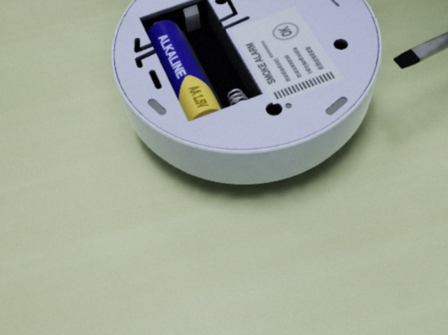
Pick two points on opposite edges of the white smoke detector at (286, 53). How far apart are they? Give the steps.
Real size ≈ 10.1 cm
Opposite edges: (125, 107), (378, 23)
Size in the image = √((378 − 125)² + (107 − 23)²) = 267 px
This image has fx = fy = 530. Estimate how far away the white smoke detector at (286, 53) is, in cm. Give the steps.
Depth = focal length × real size / size in the image = 530 × 10.1 / 267 = 20.0 cm
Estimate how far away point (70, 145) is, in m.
0.23
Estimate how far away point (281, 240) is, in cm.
20.0
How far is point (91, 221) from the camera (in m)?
0.21
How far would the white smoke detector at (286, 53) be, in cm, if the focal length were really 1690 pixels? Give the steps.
Depth = focal length × real size / size in the image = 1690 × 10.1 / 267 = 63.9 cm
